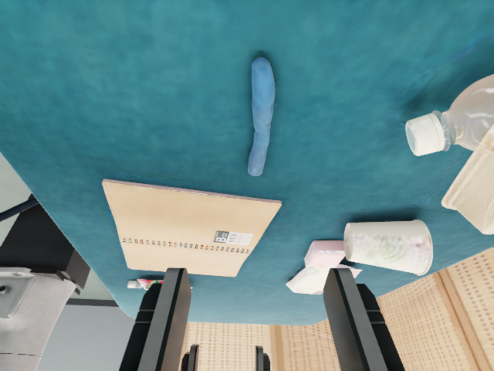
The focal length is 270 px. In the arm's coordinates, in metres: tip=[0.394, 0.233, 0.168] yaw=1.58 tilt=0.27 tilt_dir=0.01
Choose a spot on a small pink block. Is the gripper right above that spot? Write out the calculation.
Small pink block: pixel (336, 250)
Spot straight below the gripper: (252, 80)
Error right in the picture ≈ 0.135 m
Error up in the picture ≈ -0.289 m
Picture right, in the arm's axes = (cos(yaw), sin(yaw)) = (cos(1.58), sin(1.58)) = (-0.009, 1.000)
Picture up, in the arm's axes = (-sin(yaw), cos(yaw)) = (-1.000, -0.009)
Move = error right × picture right + error up × picture up = 0.135 × (-0.009, 1.000) + (-0.289) × (-1.000, -0.009) = (0.288, 0.138) m
Goal = tip + move = (0.394, 0.233) + (0.288, 0.138) = (0.682, 0.371) m
Length of the move = √(0.288² + 0.138²) = 0.319 m
Lined up (within 0.02 m)? 0.319 ≥ 0.02, so no
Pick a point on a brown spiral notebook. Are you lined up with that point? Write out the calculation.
Brown spiral notebook: pixel (219, 243)
Spot straight below the gripper: (252, 80)
Error right in the picture ≈ -0.049 m
Error up in the picture ≈ -0.289 m
Picture right, in the arm's axes = (cos(yaw), sin(yaw)) = (cos(1.58), sin(1.58)) = (-0.009, 1.000)
Picture up, in the arm's axes = (-sin(yaw), cos(yaw)) = (-1.000, -0.009)
Move = error right × picture right + error up × picture up = -0.049 × (-0.009, 1.000) + (-0.289) × (-1.000, -0.009) = (0.289, -0.046) m
Goal = tip + move = (0.394, 0.233) + (0.289, -0.046) = (0.683, 0.187) m
Length of the move = √(0.289² + (-0.046)²) = 0.293 m
Lined up (within 0.02 m)? 0.293 ≥ 0.02, so no
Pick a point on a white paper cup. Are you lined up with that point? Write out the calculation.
White paper cup: pixel (372, 242)
Spot straight below the gripper: (252, 80)
Error right in the picture ≈ 0.158 m
Error up in the picture ≈ -0.212 m
Picture right, in the arm's axes = (cos(yaw), sin(yaw)) = (cos(1.58), sin(1.58)) = (-0.009, 1.000)
Picture up, in the arm's axes = (-sin(yaw), cos(yaw)) = (-1.000, -0.009)
Move = error right × picture right + error up × picture up = 0.158 × (-0.009, 1.000) + (-0.212) × (-1.000, -0.009) = (0.211, 0.160) m
Goal = tip + move = (0.394, 0.233) + (0.211, 0.160) = (0.605, 0.393) m
Length of the move = √(0.211² + 0.160²) = 0.265 m
Lined up (within 0.02 m)? 0.265 ≥ 0.02, so no
